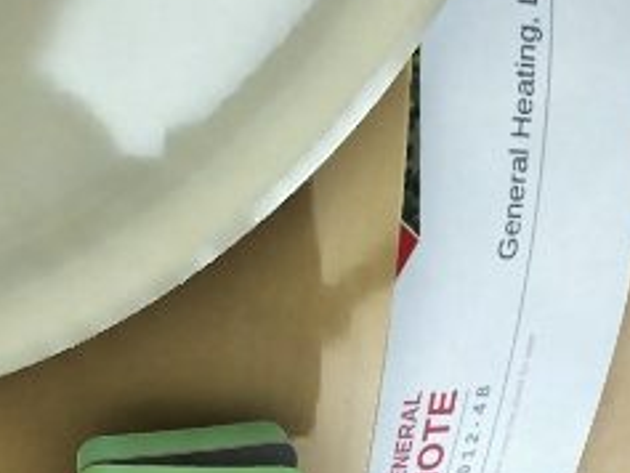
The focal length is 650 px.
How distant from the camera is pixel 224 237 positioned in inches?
3.54

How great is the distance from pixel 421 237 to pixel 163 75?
7.7 centimetres

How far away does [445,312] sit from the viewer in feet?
0.516

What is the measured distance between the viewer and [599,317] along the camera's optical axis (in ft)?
0.545

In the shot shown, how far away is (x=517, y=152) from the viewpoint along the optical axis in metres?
0.148

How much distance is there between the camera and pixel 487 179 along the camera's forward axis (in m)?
0.149

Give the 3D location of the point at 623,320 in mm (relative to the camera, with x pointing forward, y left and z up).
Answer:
(174, -90, -23)

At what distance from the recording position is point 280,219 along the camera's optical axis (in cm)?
11.4

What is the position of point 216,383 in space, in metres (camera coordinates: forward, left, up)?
(0.122, 0.019, -0.028)

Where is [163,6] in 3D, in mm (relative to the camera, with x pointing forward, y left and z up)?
(93, 22, 35)

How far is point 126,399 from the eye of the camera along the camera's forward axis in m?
0.120

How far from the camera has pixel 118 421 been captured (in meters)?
0.121

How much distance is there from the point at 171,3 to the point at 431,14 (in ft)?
0.128

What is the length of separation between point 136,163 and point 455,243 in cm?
8.2

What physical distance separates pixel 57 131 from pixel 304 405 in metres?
0.070

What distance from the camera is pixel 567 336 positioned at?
6.53 inches

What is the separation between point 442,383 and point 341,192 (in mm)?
73
